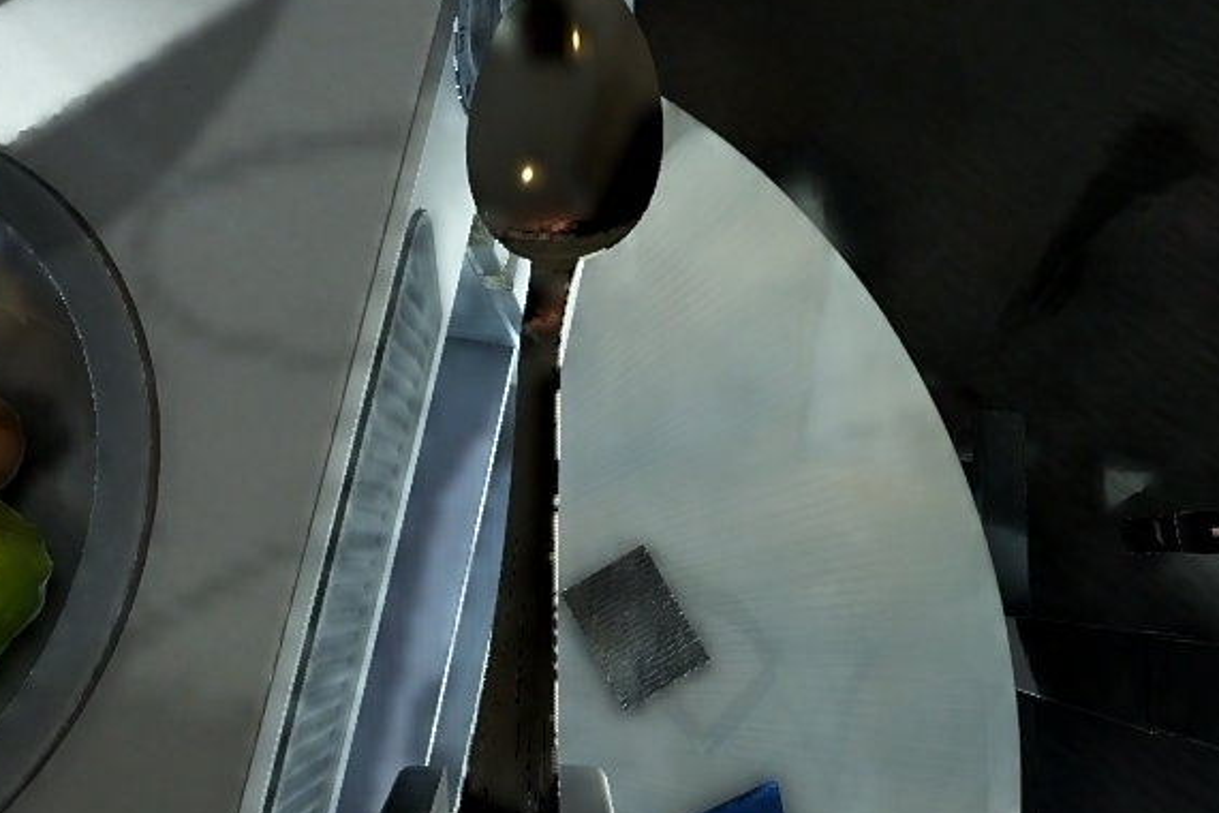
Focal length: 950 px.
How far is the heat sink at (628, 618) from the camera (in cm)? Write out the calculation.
Physical size ≈ 7.9 cm
Opposite edges: (600, 569), (667, 684)
Size in pixels = √((667 − 600)² + (684 − 569)²) = 133 px
Depth = focal length × physical size / size in pixels = 950 × 7.9 / 133 = 56.4 cm
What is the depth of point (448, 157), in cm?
24.9
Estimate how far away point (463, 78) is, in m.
0.249
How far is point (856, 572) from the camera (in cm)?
59.4
